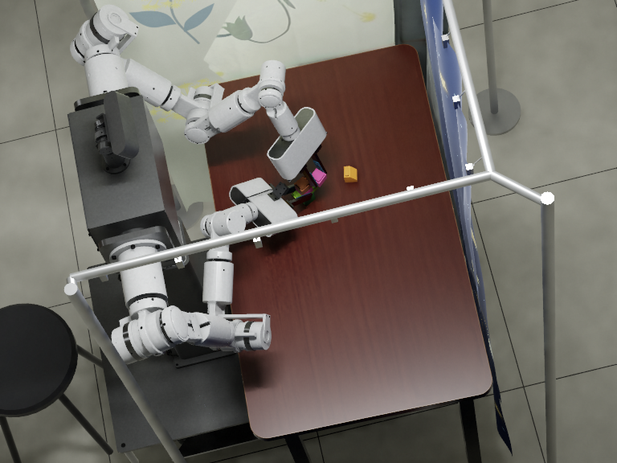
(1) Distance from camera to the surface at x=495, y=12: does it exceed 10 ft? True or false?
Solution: true
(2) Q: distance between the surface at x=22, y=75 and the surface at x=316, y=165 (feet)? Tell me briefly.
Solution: Close to 5.4 ft.
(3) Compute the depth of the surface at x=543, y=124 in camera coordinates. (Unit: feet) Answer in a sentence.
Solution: It's 17.5 ft away.
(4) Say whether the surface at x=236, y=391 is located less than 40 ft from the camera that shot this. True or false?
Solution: true
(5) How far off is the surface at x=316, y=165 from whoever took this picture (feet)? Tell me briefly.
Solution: Roughly 14.3 ft.
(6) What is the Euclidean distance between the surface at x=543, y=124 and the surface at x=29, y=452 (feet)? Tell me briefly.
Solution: Close to 6.0 ft.
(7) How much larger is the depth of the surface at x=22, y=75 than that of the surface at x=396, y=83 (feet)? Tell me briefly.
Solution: Just about 3.5 ft.
